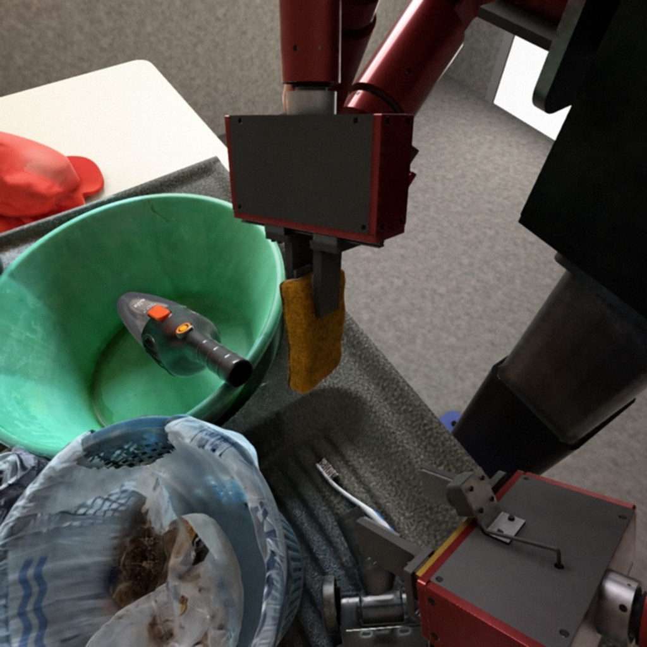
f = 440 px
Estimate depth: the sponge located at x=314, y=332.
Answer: 380 mm
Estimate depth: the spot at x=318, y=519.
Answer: 564 mm
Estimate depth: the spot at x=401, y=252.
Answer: 1908 mm
